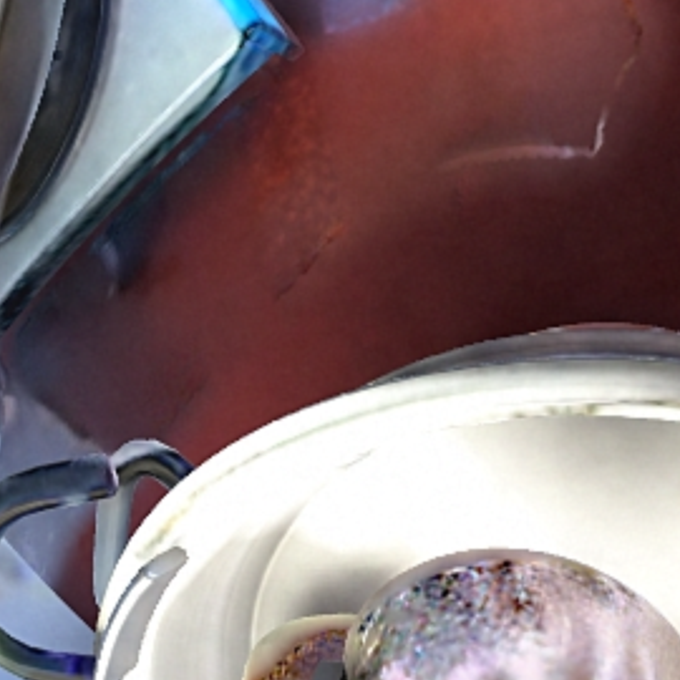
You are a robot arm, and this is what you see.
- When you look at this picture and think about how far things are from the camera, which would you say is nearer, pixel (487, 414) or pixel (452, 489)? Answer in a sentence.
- Pixel (487, 414) is closer.
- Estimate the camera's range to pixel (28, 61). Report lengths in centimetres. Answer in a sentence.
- It's roughly 23.0 cm from the lens.
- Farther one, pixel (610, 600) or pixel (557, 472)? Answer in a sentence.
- Pixel (557, 472) is farther.
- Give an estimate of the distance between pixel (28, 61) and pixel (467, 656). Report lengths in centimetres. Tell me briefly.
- Roughly 24.9 cm.
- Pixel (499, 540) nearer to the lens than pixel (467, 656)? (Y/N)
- N
